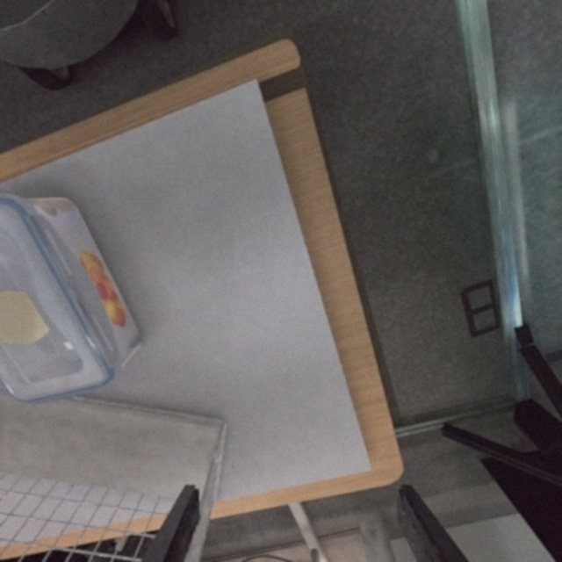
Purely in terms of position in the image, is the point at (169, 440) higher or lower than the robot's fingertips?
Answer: higher
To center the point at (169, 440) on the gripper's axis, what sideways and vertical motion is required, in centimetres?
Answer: left by 16, then down by 11
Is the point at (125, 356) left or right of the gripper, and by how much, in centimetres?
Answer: left by 17
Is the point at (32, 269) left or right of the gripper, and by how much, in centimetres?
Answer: left by 22
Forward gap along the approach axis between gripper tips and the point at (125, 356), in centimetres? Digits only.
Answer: 18
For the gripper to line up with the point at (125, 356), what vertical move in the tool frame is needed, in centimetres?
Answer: up by 2
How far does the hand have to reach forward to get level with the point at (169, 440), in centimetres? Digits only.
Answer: 25
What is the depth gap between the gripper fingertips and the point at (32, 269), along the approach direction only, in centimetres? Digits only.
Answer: 12
